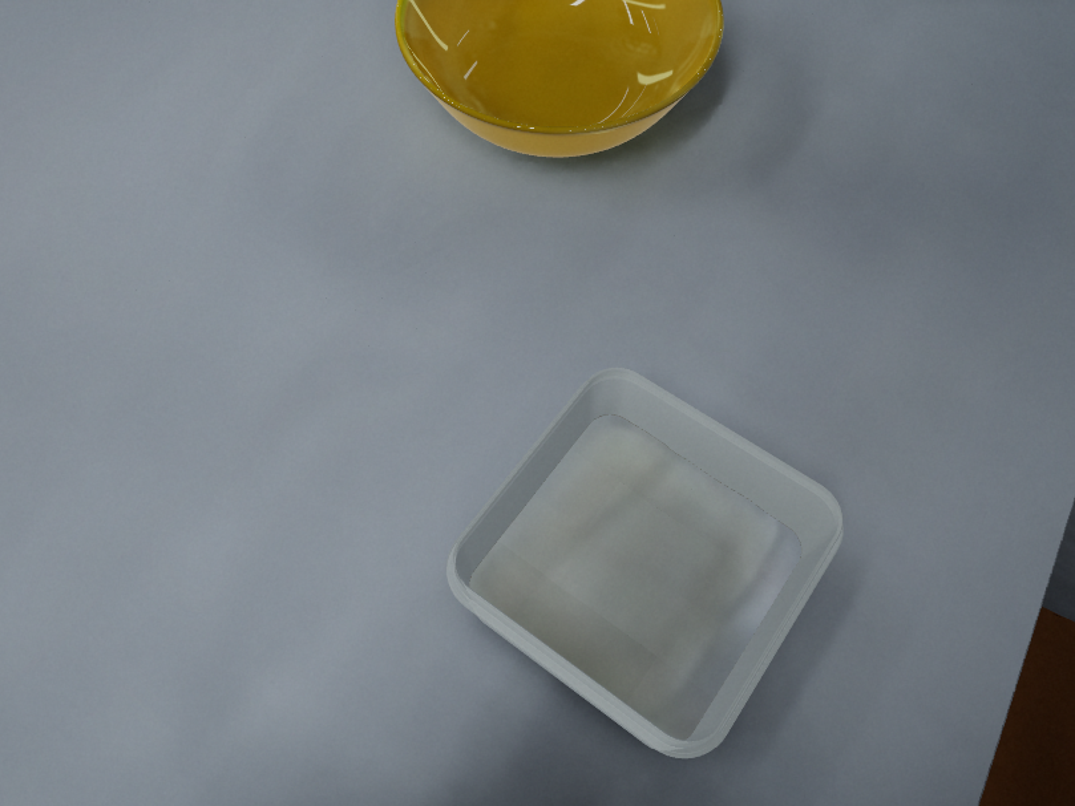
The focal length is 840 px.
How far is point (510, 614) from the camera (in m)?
0.28
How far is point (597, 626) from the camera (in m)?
0.28
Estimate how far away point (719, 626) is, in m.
0.28
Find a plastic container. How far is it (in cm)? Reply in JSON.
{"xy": [622, 391], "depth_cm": 29.8}
